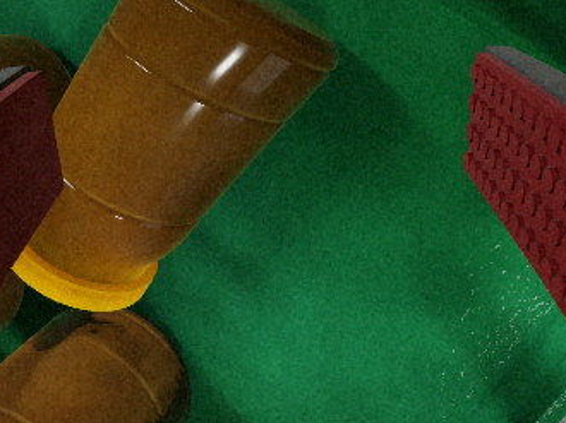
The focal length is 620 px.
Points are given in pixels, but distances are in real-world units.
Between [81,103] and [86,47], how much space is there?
0.065 m

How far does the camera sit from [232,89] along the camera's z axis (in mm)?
159

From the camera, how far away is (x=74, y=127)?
0.557 ft

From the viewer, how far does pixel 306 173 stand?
0.215 metres

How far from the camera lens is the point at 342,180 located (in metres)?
0.212

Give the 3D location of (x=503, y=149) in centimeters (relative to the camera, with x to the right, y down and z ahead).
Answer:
(3.2, -0.9, 8.6)

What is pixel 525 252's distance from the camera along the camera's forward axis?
0.079 m

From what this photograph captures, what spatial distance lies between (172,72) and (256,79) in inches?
0.86

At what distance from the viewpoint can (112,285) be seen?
196 mm

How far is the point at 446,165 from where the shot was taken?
0.201m

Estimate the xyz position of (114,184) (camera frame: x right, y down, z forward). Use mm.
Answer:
(-47, -8, 170)

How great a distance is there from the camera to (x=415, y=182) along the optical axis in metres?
0.206
